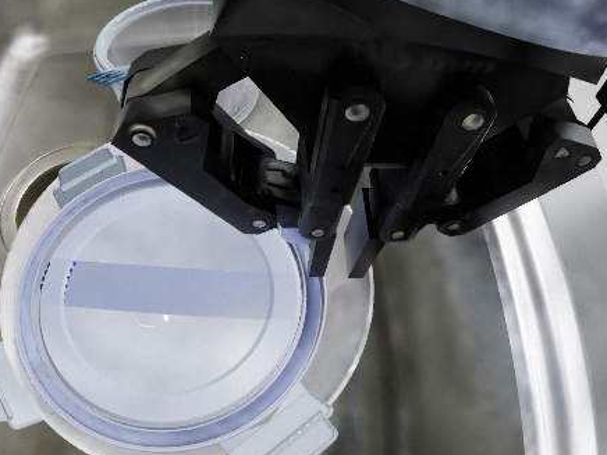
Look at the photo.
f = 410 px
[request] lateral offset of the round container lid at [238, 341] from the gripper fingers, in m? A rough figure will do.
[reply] left: 0.04 m
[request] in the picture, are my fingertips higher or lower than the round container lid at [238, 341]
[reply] higher
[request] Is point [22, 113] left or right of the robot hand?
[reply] left
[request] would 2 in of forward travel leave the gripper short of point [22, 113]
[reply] yes
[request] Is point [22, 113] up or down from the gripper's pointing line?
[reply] up
